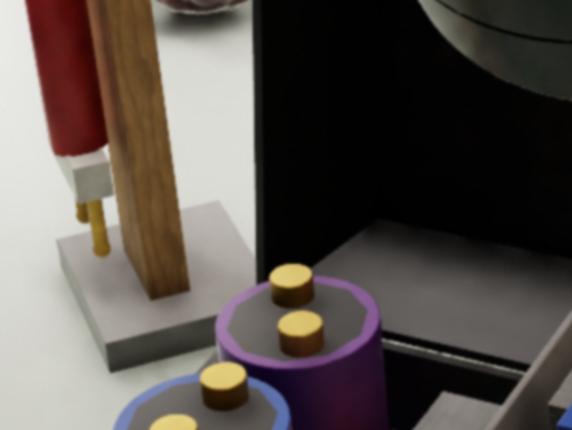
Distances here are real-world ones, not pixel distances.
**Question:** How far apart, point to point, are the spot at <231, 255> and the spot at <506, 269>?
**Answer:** Somewhere around 11.9 centimeters.

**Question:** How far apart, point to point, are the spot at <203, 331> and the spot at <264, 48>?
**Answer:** Somewhere around 13.3 centimeters.

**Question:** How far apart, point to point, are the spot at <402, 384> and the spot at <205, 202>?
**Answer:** Somewhere around 19.5 centimeters.

